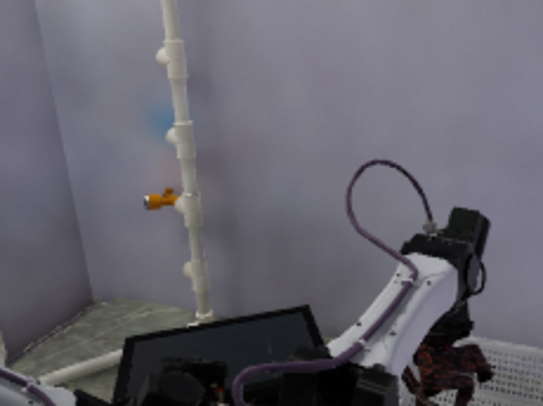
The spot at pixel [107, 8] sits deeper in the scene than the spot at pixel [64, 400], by 19 inches.
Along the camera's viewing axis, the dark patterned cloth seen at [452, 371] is 30 inches out.
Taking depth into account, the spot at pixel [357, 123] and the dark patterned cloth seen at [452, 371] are 19 inches apart.
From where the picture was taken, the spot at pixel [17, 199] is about 51 inches away.
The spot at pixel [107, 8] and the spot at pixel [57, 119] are 12 inches apart.
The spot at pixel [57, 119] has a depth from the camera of 53 inches.
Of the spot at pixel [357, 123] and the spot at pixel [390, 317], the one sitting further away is the spot at pixel [357, 123].
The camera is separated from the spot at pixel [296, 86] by 40 inches.
